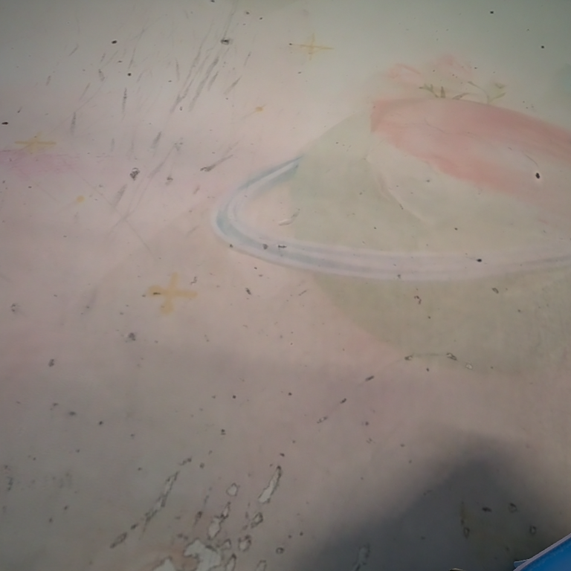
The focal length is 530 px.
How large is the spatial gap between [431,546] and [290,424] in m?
0.075

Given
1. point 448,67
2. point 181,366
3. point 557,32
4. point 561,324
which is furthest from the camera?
point 557,32

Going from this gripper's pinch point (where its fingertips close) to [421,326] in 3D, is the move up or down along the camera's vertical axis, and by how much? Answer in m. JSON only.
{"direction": "up", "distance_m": 0.034}

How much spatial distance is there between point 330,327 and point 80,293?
0.413 ft

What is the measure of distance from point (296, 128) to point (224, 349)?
0.509 ft

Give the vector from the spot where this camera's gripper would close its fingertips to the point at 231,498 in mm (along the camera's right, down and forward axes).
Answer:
(-24, 34, 128)

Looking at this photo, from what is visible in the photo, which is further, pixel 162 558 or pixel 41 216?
pixel 41 216

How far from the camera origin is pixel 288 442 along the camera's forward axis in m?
0.232

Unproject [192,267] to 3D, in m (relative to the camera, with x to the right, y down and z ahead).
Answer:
(-0.049, -0.009, 0.275)

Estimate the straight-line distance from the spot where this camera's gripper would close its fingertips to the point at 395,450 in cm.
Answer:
15.0

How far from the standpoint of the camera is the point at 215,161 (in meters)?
0.313

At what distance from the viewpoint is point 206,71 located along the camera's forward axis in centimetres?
35.3

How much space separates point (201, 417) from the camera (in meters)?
0.235

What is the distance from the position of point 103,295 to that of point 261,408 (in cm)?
9.8

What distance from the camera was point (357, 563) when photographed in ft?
0.686

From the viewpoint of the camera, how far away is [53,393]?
237 millimetres

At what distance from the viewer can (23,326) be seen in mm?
253

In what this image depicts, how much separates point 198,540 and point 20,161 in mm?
231

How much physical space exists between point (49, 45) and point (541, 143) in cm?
33.2

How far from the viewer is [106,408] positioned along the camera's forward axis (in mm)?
235

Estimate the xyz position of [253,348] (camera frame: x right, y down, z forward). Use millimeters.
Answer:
(-15, 30, 254)

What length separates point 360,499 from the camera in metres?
0.221

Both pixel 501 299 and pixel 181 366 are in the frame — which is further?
pixel 501 299

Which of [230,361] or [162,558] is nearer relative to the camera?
[162,558]

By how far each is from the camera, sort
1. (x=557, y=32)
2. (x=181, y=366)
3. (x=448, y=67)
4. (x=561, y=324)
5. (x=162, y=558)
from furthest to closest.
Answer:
1. (x=557, y=32)
2. (x=448, y=67)
3. (x=561, y=324)
4. (x=181, y=366)
5. (x=162, y=558)

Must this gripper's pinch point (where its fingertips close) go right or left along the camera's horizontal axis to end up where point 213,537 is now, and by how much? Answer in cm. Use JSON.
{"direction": "left", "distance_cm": 3.0}

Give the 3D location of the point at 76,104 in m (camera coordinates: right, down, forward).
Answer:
(-0.131, -0.114, 0.332)
